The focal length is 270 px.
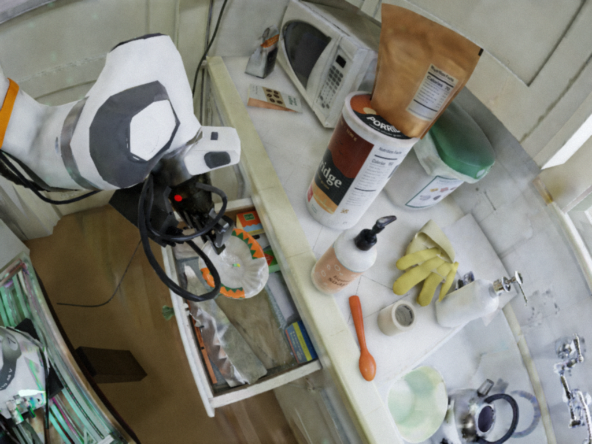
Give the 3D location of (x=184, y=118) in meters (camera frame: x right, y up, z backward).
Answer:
(-0.126, 0.116, -0.267)

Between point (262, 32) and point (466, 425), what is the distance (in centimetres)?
134.5

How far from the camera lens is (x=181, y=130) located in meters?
0.27

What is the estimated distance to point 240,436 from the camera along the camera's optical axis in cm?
92.3

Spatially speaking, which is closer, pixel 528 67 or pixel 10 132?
pixel 10 132

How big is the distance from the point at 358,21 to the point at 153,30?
2.404ft

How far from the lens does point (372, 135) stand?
1.126 feet

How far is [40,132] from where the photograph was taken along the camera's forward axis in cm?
16.7

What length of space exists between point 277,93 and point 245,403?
126.2 centimetres

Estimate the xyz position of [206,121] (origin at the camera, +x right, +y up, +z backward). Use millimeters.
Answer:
(-378, 426, -1032)

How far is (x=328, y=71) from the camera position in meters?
0.60

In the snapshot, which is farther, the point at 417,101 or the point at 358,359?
the point at 358,359

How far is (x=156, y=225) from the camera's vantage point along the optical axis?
0.26m

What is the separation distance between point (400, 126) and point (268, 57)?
0.58 metres

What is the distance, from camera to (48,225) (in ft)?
3.58

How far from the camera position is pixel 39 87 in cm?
60.5

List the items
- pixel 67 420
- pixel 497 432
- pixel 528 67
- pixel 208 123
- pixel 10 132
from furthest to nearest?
pixel 208 123 → pixel 497 432 → pixel 67 420 → pixel 528 67 → pixel 10 132
